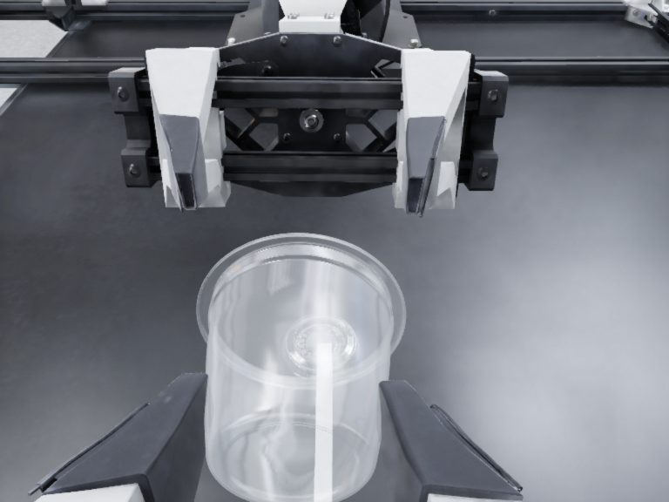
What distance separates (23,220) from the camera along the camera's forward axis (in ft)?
1.338

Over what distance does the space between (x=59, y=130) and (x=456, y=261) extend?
1.262ft

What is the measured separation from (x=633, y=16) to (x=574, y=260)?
486mm

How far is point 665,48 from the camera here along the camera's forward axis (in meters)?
0.635

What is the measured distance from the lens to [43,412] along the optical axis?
29.2cm

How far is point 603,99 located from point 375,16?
24.6 centimetres

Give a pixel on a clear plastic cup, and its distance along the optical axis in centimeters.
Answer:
[311, 377], 8.2 centimeters

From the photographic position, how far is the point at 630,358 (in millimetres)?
318

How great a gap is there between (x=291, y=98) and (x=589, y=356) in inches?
9.30

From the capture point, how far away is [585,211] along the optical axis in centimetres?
41.7

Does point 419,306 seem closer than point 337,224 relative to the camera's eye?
Yes

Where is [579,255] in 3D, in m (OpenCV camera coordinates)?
(0.174, 0.003, 0.381)

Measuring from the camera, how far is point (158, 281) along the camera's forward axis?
363 mm

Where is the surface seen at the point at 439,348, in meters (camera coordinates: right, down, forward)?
(0.063, 0.059, 0.323)

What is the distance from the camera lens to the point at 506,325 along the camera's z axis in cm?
33.6

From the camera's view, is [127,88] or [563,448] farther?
[563,448]

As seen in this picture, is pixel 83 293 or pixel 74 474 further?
pixel 83 293

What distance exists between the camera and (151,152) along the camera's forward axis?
0.712 feet
